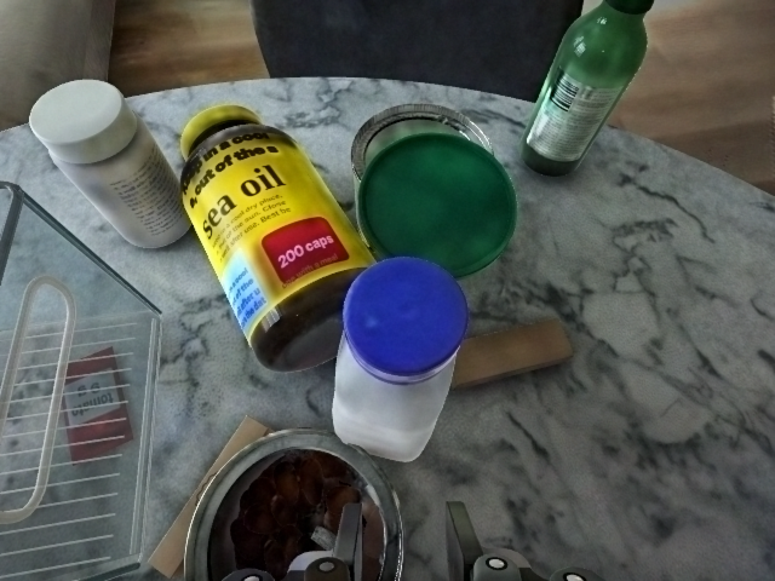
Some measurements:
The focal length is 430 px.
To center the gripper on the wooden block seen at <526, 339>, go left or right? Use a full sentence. With the gripper as reference, the wooden block seen at <526, 339> sits to the right.
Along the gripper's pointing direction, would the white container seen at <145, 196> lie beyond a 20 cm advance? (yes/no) No
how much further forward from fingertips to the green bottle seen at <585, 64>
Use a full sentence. The axial distance from the jaws to the green bottle seen at <585, 64> is 8.3 cm.
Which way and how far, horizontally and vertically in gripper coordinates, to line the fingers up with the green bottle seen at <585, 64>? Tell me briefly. Go 10.9 cm to the right and 22.3 cm up.
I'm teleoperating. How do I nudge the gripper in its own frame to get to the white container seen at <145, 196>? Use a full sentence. Move 14.9 cm to the left, 14.8 cm up and 8.9 cm forward.
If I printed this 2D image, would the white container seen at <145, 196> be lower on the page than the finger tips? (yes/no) No.
